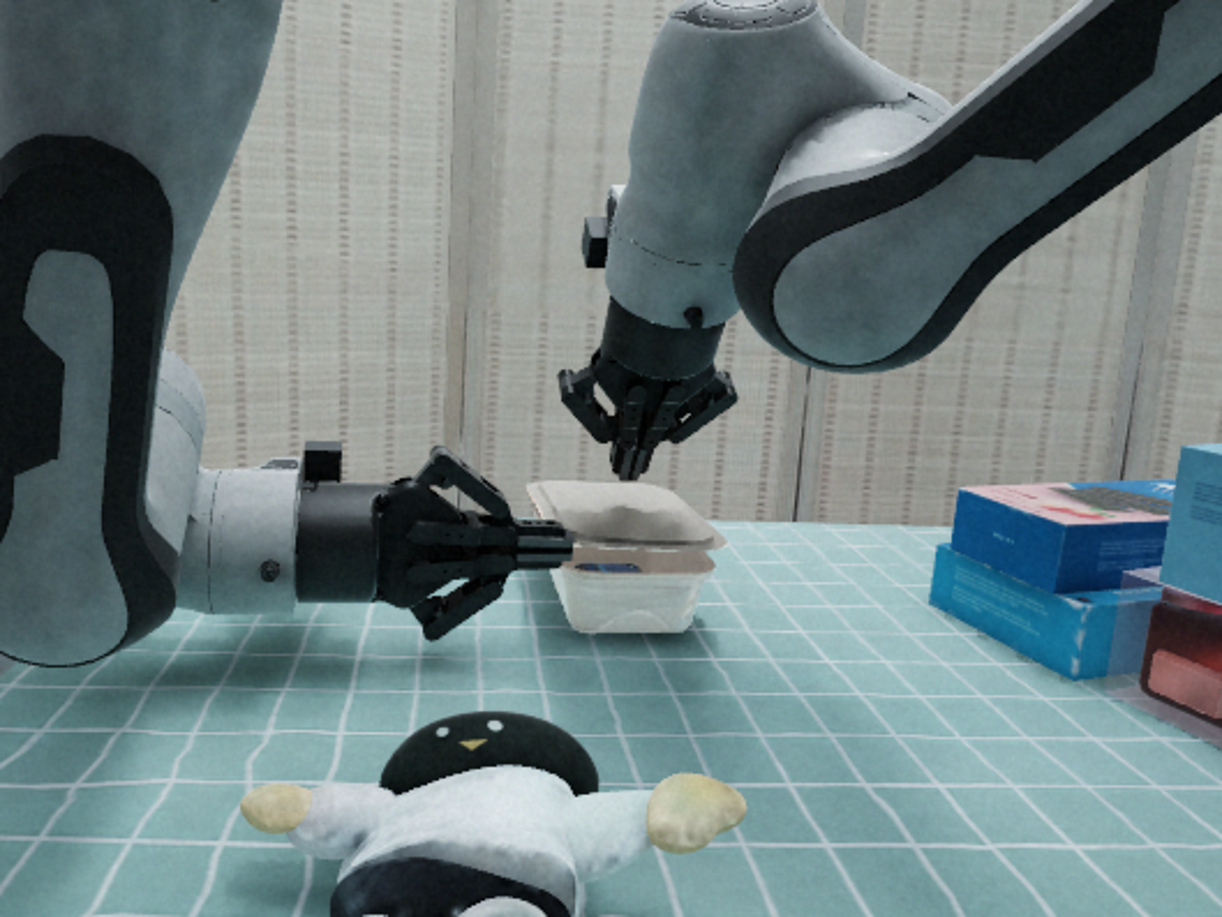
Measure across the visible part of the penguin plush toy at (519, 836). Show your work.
Physical size ~ 17.1 cm
Endpoints: (287, 836), (718, 836)
Size in the image = 718 - 287 = 431 px
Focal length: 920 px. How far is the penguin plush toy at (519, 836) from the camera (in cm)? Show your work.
Depth = focal length * physical size / size in the image = 920 * 17.1 / 431 = 36.5 cm
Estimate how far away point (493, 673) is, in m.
0.581
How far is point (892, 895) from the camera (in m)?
0.390
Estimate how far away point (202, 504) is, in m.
0.528
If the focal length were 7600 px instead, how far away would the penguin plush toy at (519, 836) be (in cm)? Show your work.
Depth = focal length * physical size / size in the image = 7600 * 17.1 / 431 = 301.5 cm
